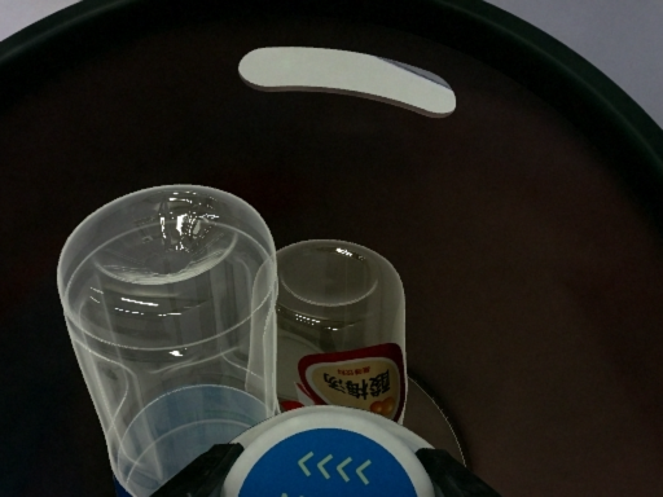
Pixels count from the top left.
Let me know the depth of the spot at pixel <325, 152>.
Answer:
around 240mm
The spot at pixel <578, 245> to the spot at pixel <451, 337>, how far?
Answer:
around 126mm
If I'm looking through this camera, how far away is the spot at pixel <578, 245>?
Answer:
around 193mm
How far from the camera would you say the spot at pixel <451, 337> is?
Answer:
around 312mm
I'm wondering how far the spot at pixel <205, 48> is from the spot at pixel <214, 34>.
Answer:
around 6mm
